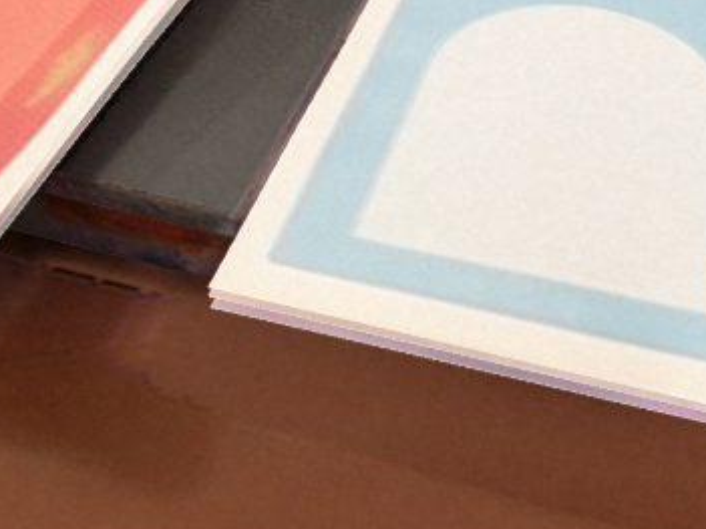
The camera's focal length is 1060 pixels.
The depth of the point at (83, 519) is 20 cm.
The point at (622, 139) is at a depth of 24 cm.
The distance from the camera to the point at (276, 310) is 20 cm.
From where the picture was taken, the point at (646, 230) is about 21 cm away.
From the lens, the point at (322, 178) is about 22 cm away.
